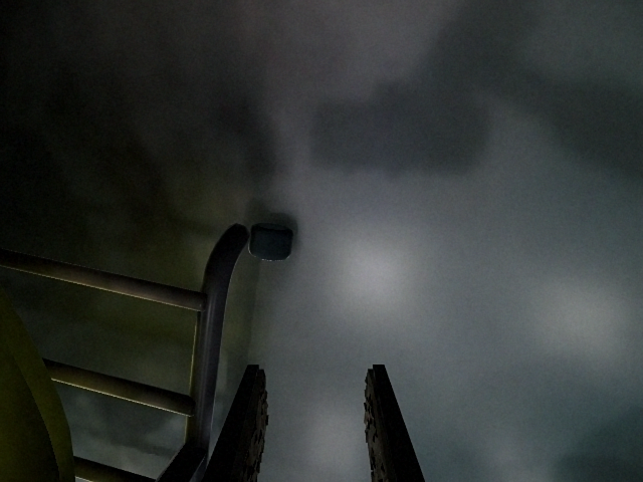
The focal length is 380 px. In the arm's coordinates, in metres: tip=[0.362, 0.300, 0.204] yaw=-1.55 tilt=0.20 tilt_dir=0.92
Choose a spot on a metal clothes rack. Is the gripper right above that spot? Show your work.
Metal clothes rack: pixel (207, 349)
Spot straight below the gripper: (359, 246)
Offset right in the image ≈ -0.122 m
Offset up in the image ≈ -0.070 m
Image right, in the arm's axes = (cos(yaw), sin(yaw)) = (cos(-1.55), sin(-1.55)) = (0.021, -1.000)
Image up, in the arm's axes = (-sin(yaw), cos(yaw)) = (1.000, 0.021)
Move = offset right * image right + offset up * image up = -0.122 * (0.021, -1.000) + (-0.070) * (1.000, 0.021) = (-0.073, 0.121) m
Target = tip + move = (0.362, 0.300) + (-0.073, 0.121) = (0.289, 0.421) m
Distance to move = sqrt((-0.073)^2 + 0.121^2) = 0.141 m
Lined up (within 0.02 m)? 0.141 >= 0.02, so no
